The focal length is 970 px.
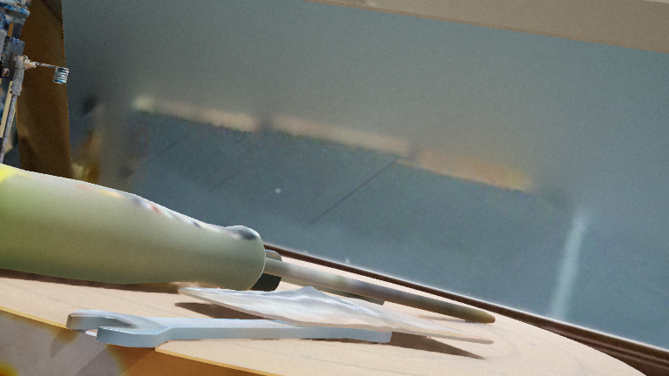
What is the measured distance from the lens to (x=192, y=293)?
0.318m

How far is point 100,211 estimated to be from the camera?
32.1cm

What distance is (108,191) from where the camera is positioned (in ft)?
1.085

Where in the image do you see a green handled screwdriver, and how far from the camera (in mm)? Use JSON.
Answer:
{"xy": [62, 225], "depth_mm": 311}

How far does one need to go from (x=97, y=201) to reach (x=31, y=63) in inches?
21.28

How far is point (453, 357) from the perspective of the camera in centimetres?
34.3

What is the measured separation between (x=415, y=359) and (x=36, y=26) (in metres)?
1.063

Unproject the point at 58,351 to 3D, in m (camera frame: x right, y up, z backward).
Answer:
(-0.071, -0.042, -0.250)

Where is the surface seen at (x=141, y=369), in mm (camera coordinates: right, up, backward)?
(-49, -46, -247)

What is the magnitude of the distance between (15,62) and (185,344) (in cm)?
62.4

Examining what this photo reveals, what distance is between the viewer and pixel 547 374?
1.153 ft

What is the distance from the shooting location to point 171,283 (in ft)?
1.212

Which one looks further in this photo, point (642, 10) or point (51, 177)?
point (642, 10)

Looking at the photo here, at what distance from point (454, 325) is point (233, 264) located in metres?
0.122

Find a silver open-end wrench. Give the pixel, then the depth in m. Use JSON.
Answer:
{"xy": [136, 333], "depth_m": 0.241}

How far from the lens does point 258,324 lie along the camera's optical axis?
0.295m

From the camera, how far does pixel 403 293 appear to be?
43.1cm

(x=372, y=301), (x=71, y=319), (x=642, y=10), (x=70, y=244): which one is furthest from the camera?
(x=642, y=10)

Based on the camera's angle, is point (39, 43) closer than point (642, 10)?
No
